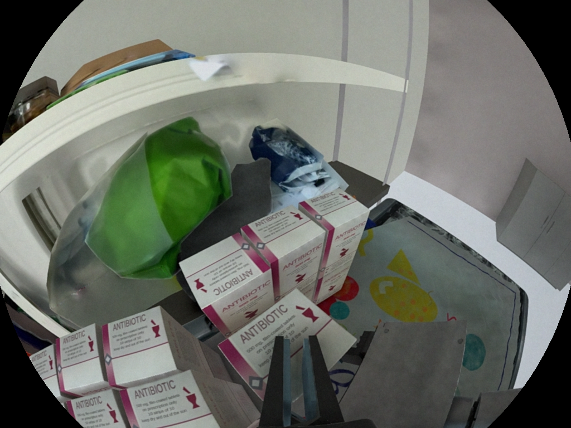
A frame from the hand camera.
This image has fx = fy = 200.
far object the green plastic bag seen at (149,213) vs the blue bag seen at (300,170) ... The blue bag.
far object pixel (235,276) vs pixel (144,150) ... Pixel (144,150).
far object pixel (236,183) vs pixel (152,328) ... Pixel (236,183).
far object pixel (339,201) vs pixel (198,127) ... Pixel (198,127).
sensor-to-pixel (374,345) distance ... 14 cm.
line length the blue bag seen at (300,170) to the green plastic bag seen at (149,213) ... 35 cm.
